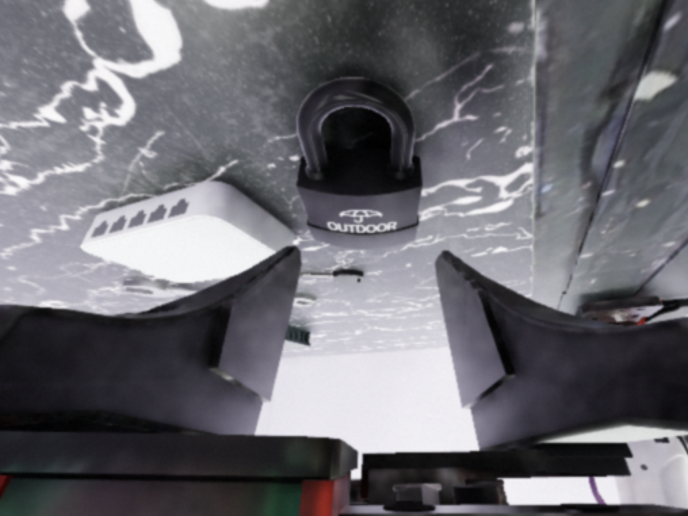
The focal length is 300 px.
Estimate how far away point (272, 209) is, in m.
0.18
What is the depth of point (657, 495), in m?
0.25
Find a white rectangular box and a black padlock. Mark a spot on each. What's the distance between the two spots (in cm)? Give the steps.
White rectangular box: pixel (187, 230), depth ≈ 15.6 cm
Black padlock: pixel (382, 194), depth ≈ 12.3 cm
Gap in the image plane ≈ 10.1 cm
Depth gap = 15.6 - 12.3 = 3.3 cm
Total distance = √(gap in the image plane² + depth gap²) = √(10.1² + 3.3²) = 10.6 cm
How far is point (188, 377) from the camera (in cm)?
6.8
